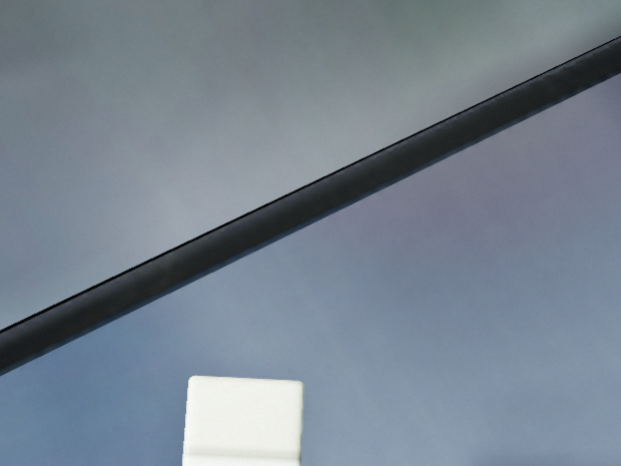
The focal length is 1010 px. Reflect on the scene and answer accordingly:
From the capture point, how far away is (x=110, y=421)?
144 mm

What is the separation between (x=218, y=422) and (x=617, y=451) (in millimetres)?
84

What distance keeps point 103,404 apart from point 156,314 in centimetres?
1.5

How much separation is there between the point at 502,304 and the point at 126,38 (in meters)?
0.075

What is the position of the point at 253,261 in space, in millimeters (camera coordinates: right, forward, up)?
(-9, 156, -4)

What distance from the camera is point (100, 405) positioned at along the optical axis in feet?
0.474

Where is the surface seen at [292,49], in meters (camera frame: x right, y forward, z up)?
(-0.003, 0.170, 0.031)

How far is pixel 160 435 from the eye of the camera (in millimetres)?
144

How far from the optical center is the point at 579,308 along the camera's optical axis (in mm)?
161

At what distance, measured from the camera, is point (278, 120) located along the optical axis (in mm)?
165

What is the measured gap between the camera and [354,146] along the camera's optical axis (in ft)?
0.541

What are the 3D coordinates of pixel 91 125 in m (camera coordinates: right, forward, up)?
(-0.035, 0.159, 0.017)

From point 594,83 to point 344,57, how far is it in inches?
2.53

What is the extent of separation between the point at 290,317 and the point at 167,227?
0.023 m

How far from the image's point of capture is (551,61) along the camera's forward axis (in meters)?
0.177

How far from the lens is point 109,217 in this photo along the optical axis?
154mm

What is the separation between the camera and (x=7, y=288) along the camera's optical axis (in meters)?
0.148
